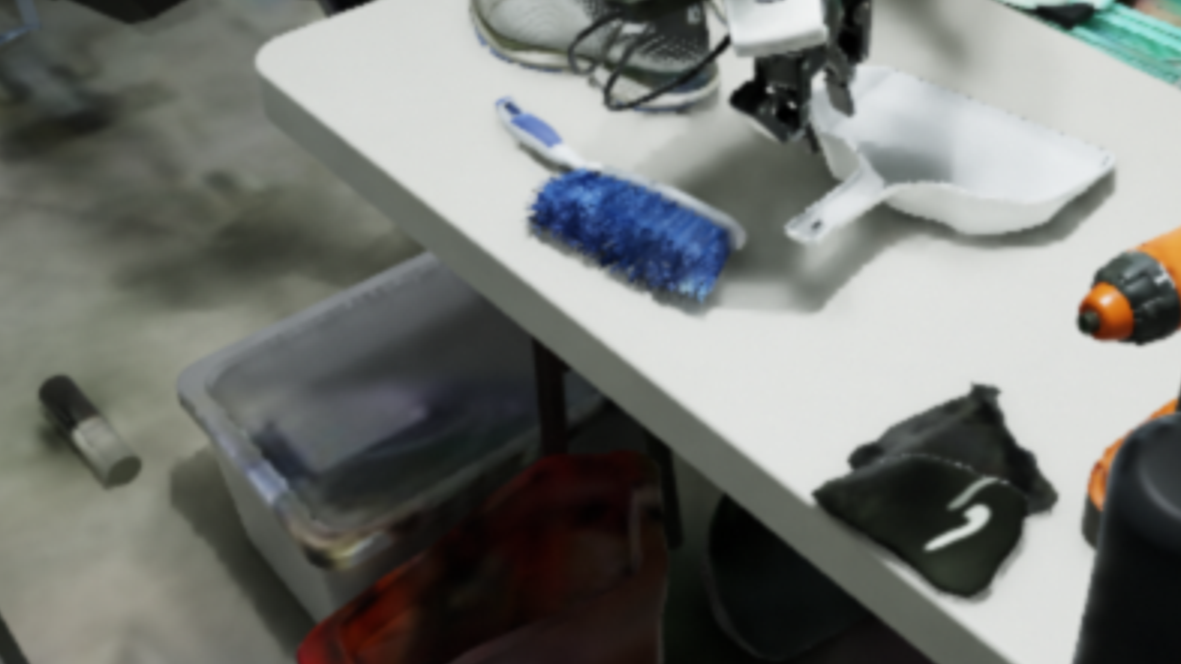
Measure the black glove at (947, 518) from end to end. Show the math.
Real span ≈ 10.6 cm
Opposite edges: (867, 465), (1006, 558)
Span in the image = √((1006 − 867)² + (558 − 465)²) = 167 px
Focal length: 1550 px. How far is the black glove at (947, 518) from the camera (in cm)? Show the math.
Depth = focal length × real span / span in the image = 1550 × 10.6 / 167 = 98.4 cm
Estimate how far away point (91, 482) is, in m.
2.121
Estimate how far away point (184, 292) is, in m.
2.450
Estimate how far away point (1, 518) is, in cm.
206.3
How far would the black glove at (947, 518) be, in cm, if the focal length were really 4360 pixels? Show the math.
Depth = focal length × real span / span in the image = 4360 × 10.6 / 167 = 276.7 cm
